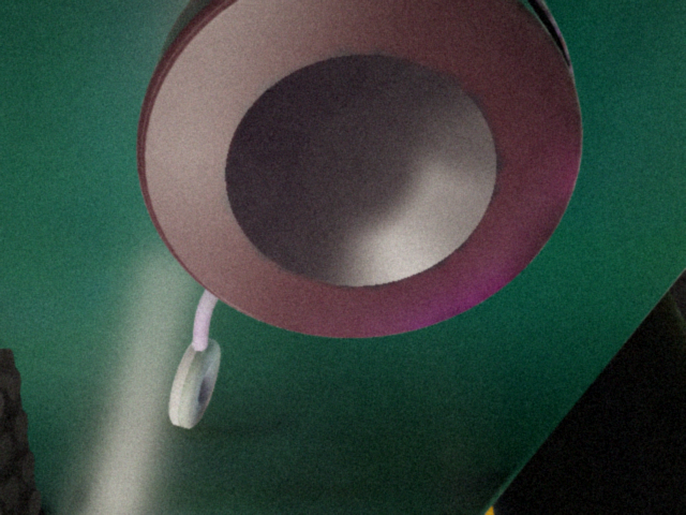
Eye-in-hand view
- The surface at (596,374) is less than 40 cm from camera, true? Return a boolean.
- true
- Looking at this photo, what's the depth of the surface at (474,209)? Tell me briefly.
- Approximately 10.6 cm.
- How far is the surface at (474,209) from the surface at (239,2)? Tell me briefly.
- Around 4.3 cm.
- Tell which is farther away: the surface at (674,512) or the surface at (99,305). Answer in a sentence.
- That's the surface at (674,512).
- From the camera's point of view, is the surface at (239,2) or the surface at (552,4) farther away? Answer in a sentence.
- The surface at (552,4) is the farther one.
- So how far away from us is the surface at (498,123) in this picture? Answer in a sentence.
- It's about 9.7 cm away.
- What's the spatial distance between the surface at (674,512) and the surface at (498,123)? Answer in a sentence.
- It's about 33.3 cm.
